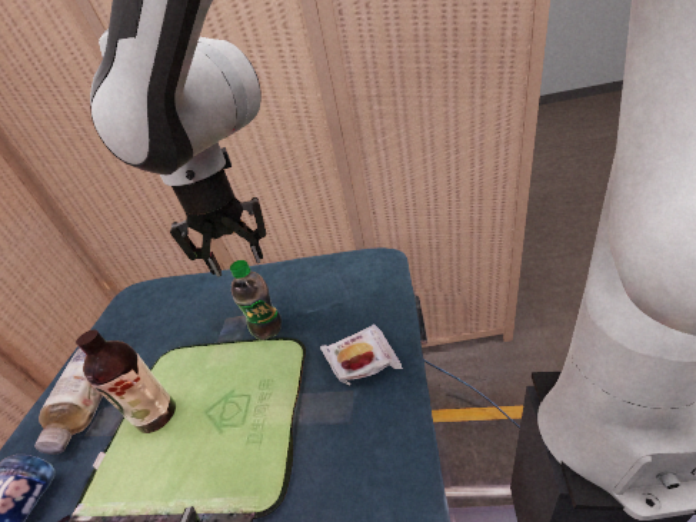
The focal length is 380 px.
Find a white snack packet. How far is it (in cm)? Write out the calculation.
Position in the image: (360, 353)
Opposite edges: (333, 369), (390, 345)
Size in the image = √((390 − 333)² + (369 − 345)²) = 62 px
Actual size ≈ 9.9 cm
Distance from the camera = focal length × actual size ÷ size in the image = 380 × 9.9 ÷ 62 = 60.7 cm
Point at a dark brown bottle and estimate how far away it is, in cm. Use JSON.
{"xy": [126, 389], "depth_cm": 52.6}
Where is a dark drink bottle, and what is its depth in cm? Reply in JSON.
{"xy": [253, 306], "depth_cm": 64.5}
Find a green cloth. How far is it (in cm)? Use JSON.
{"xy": [223, 455], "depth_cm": 53.4}
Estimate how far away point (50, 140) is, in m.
1.115
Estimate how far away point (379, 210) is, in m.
1.106
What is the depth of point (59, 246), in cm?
126.4
